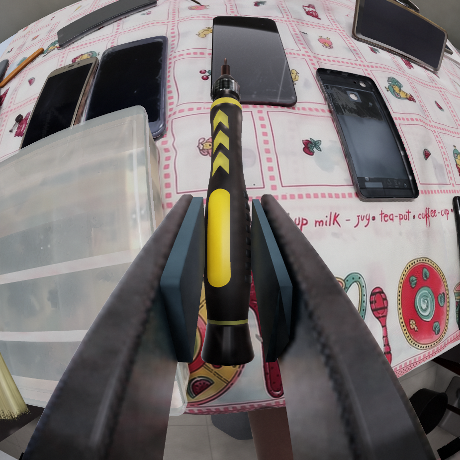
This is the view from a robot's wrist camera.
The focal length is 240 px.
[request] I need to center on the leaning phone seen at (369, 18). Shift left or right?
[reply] Right, that's it.
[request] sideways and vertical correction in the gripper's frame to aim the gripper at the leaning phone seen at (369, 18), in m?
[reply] The gripper should go 0.197 m right and 0.220 m up.
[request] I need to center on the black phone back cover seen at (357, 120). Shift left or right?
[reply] Right, that's it.
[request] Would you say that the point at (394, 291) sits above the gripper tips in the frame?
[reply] No.
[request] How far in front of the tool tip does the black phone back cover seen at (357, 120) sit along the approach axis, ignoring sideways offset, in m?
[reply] About 0.152 m, forward only.
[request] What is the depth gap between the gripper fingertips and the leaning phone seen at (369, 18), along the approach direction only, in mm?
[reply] About 238 mm along the axis.
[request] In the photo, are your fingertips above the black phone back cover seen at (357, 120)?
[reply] No.
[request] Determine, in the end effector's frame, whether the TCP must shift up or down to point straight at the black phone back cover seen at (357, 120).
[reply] The gripper should go up.
